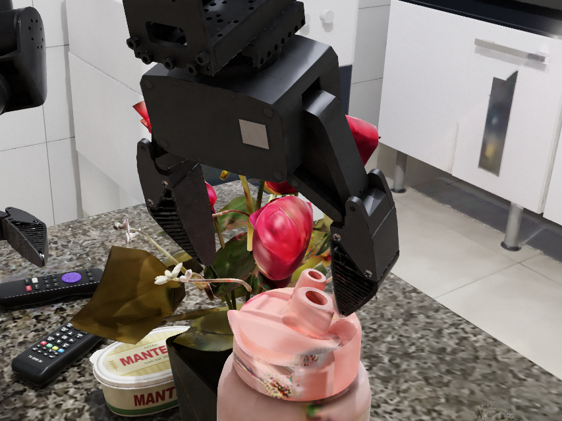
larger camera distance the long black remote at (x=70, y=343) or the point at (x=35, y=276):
The point at (x=35, y=276).
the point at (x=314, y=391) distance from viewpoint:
46.6 cm.
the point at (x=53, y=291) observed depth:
94.3 cm.
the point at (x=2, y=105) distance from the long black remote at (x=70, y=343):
36.7 cm.
